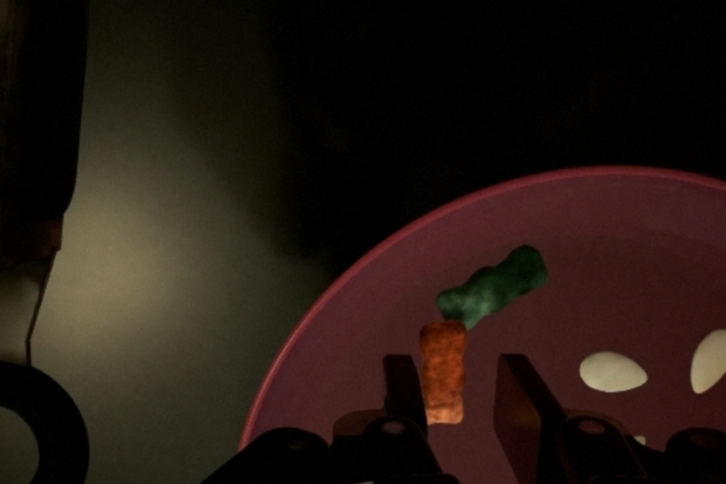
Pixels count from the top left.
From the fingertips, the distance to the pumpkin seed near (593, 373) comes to 42 millimeters.
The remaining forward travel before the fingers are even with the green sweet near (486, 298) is 6 millimeters.
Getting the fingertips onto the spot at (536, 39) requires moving 22 millimeters to the right, 87 millimeters up and 24 millimeters forward.
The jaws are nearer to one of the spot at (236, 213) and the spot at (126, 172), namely the spot at (236, 213).
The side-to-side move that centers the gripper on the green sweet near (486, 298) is 9 millimeters to the right.
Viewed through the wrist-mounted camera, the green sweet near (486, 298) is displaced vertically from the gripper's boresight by 23 millimeters up.
